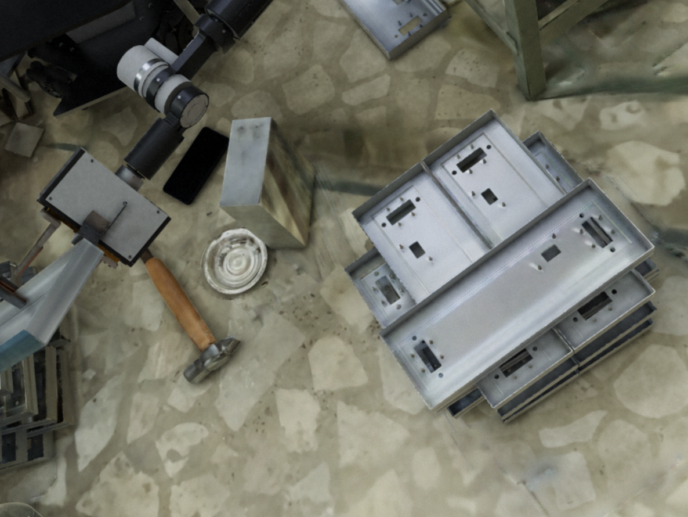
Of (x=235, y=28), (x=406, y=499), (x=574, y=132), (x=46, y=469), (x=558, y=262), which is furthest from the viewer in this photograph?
(x=46, y=469)

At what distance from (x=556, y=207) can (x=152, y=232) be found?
57.0cm

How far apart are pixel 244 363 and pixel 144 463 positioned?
0.809 feet

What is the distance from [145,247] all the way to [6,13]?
0.62m

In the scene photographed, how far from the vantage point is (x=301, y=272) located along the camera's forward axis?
138.1 centimetres

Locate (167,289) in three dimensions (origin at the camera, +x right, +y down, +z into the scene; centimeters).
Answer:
(-32.1, 5.6, 141.0)

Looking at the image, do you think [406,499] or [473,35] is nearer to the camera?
[406,499]

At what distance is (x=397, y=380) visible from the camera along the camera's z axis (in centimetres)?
126.7

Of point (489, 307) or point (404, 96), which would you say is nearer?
point (489, 307)

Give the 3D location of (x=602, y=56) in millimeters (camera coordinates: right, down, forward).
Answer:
(449, -350, 1338)

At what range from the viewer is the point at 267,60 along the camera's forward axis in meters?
1.55

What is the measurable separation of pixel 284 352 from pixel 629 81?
75.0 centimetres

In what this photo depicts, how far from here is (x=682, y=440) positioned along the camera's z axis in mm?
1113

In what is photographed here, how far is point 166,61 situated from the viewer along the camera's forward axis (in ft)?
3.38

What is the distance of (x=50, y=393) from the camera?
1331 millimetres

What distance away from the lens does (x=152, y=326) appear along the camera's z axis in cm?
143.7

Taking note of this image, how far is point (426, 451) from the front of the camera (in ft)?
3.99
